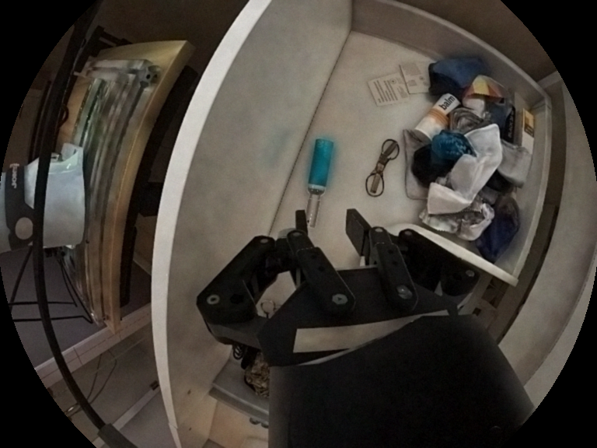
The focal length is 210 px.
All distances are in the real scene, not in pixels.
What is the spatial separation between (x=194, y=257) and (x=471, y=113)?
1.128ft

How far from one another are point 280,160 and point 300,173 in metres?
0.058

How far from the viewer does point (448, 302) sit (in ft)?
0.222

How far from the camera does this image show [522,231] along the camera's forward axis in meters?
0.157

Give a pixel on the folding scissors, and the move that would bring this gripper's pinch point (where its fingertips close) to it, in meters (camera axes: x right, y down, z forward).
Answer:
(379, 169), offset (0.082, -0.067, 0.078)

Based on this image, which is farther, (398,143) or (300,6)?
(398,143)

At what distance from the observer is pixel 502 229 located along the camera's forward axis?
0.587 feet

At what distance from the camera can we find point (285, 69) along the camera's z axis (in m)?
0.136

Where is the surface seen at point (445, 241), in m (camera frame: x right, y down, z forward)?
(0.150, 0.018, 0.175)

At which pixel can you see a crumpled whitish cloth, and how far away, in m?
[486,218], 0.171 m

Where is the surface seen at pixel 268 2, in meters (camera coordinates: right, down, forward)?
(-0.018, -0.135, 0.074)

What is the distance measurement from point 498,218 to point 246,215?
0.313 meters

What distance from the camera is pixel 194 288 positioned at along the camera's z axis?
0.485ft

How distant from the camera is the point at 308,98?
20.9cm

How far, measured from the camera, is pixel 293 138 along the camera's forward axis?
0.225 meters

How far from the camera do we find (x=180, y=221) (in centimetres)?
10.7

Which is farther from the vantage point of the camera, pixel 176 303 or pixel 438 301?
pixel 176 303

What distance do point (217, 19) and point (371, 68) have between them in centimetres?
42.4
